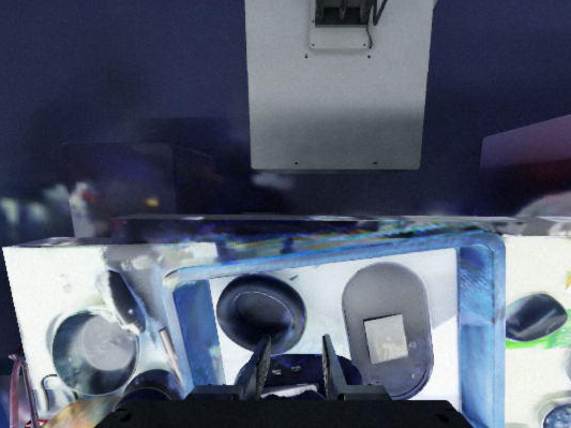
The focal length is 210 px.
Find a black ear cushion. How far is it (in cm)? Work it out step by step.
Location: (252, 312)
Edge pixels: (220, 293), (303, 334)
Span in the image = √((303 - 220)² + (334 - 293)²) = 93 px
True span ≈ 9.7 cm
Distance from the camera = focal length × true span / span in the image = 210 × 9.7 / 93 = 21.9 cm
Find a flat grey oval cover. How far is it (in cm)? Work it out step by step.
Location: (369, 303)
Edge pixels: (347, 336), (430, 326)
Span in the image = √((430 - 347)² + (336 - 326)²) = 84 px
True span ≈ 10.0 cm
Distance from the camera = focal length × true span / span in the image = 210 × 10.0 / 84 = 25.0 cm
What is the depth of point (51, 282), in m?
0.257
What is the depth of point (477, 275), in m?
0.220
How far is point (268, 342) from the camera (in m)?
0.173
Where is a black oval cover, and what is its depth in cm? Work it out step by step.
Location: (524, 320)
Edge pixels: (536, 294), (536, 339)
Span in the image = 339 - 294 = 45 px
True span ≈ 5.2 cm
Distance from the camera = focal length × true span / span in the image = 210 × 5.2 / 45 = 24.3 cm
